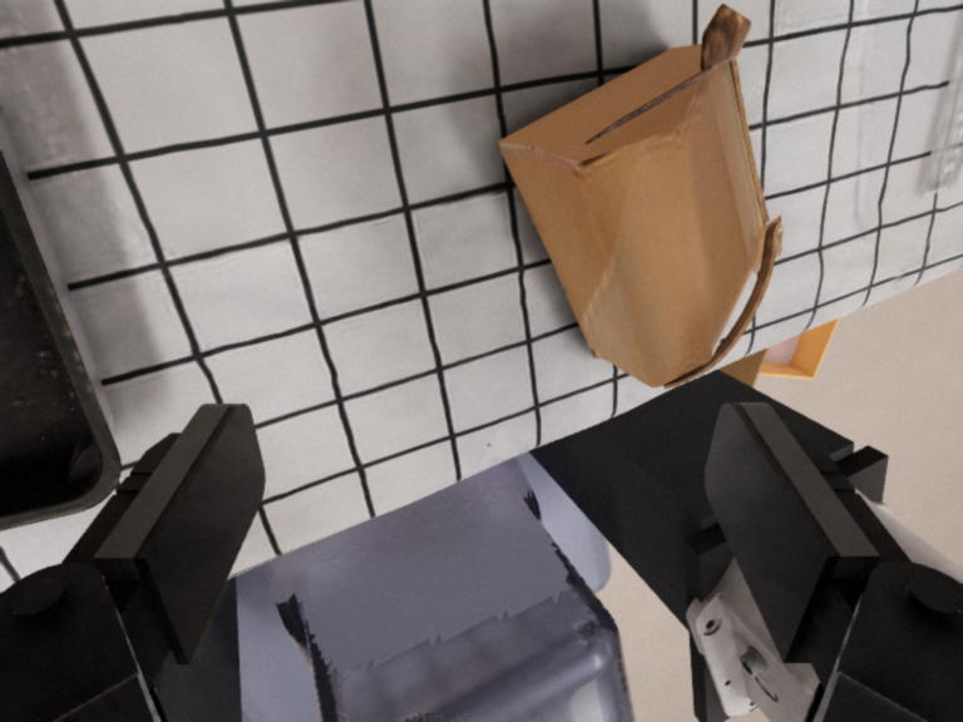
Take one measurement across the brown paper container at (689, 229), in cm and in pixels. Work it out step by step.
True span ≈ 12.2 cm
Edge pixels: (620, 76), (739, 339)
Apparent span = √((739 − 620)² + (339 − 76)²) = 289 px
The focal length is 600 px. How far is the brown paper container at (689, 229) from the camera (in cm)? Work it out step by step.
Distance = focal length × true span ÷ apparent span = 600 × 12.2 ÷ 289 = 25.3 cm
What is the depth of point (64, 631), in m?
0.065
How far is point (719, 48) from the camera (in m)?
0.212
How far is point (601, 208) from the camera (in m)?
0.213
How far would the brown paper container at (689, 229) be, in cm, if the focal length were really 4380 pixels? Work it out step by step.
Distance = focal length × true span ÷ apparent span = 4380 × 12.2 ÷ 289 = 184.9 cm
